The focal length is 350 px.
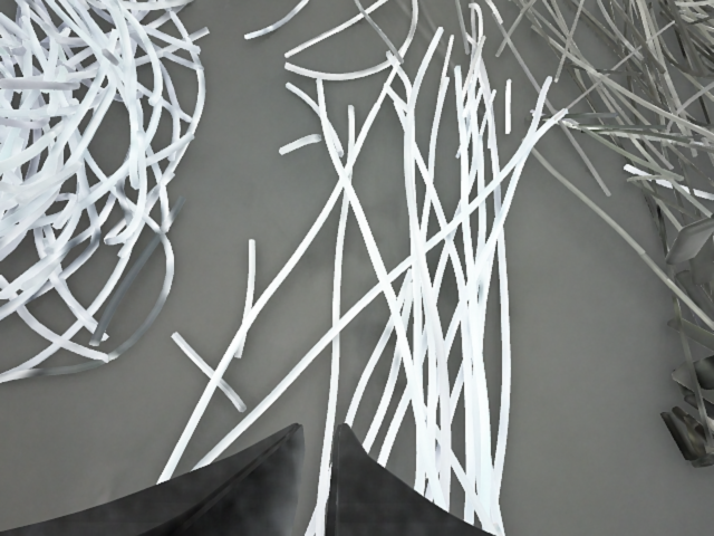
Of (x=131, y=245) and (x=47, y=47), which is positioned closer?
(x=131, y=245)

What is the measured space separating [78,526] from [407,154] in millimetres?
190

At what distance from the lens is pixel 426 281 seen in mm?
171

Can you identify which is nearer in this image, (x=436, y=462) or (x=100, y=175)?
(x=436, y=462)

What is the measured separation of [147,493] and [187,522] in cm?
1.1

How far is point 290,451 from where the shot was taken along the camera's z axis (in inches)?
3.18

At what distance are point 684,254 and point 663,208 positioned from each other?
0.246 ft

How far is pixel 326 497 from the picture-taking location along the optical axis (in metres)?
0.169

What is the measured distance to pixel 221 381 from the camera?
7.25 inches

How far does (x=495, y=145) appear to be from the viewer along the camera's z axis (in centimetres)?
24.9

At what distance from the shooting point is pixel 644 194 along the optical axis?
0.245 m

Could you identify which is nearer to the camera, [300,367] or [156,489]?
[156,489]

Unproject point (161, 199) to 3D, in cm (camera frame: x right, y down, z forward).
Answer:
(-12.4, -4.4, 22.2)

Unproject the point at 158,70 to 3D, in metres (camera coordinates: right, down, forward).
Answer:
(-0.129, -0.128, 0.227)

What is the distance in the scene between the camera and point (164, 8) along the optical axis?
274 mm

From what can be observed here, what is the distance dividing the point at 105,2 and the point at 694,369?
0.406 metres

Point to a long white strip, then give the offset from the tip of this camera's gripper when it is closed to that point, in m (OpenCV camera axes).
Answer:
(412, 207), offset (0.039, -0.080, 0.083)

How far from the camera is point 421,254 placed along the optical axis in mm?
176
